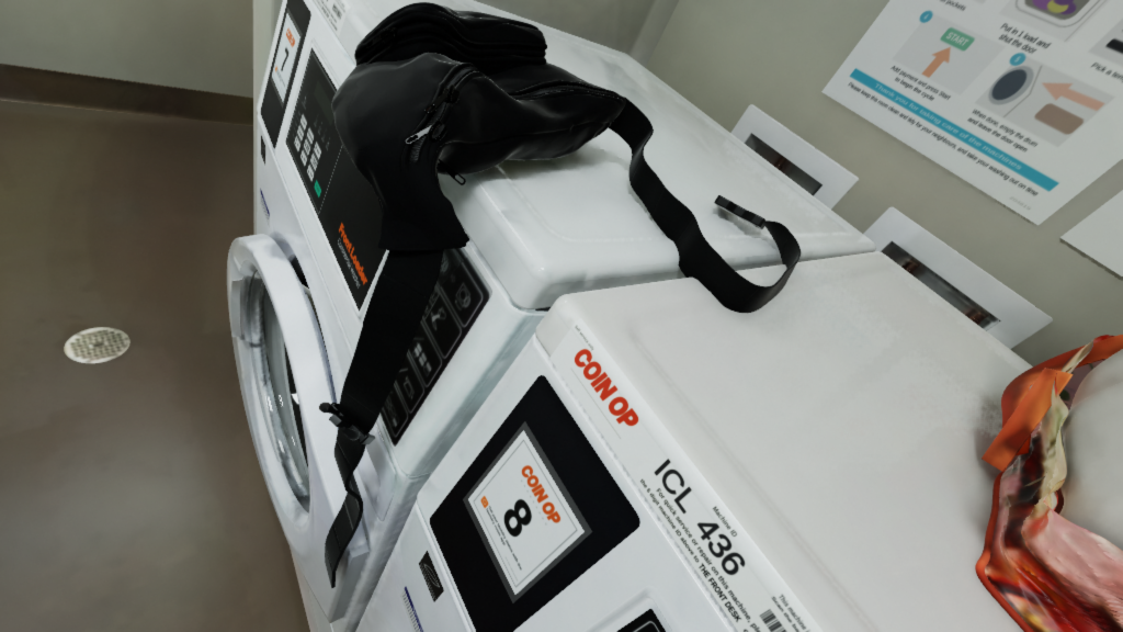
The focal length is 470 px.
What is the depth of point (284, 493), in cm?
83.9
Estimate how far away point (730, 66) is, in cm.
99.3
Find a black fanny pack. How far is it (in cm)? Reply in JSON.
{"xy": [446, 97], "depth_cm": 30.1}
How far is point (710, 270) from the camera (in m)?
0.38
